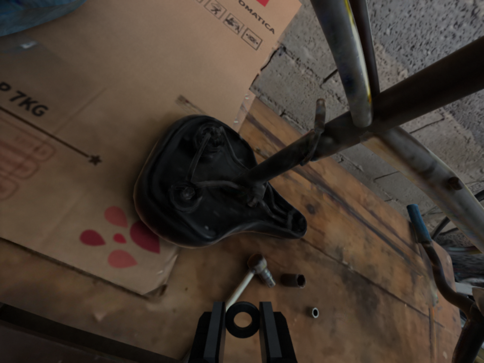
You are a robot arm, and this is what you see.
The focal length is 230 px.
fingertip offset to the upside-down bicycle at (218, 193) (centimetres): 3.6 left, 2.2 up, 21.8 forward
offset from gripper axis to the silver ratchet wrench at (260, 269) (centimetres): 2.7 right, 8.7 down
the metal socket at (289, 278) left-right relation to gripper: right
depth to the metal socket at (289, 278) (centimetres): 36.4
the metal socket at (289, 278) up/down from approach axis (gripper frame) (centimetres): 11.5 down
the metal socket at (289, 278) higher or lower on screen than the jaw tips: higher
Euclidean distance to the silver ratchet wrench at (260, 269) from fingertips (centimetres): 21.5
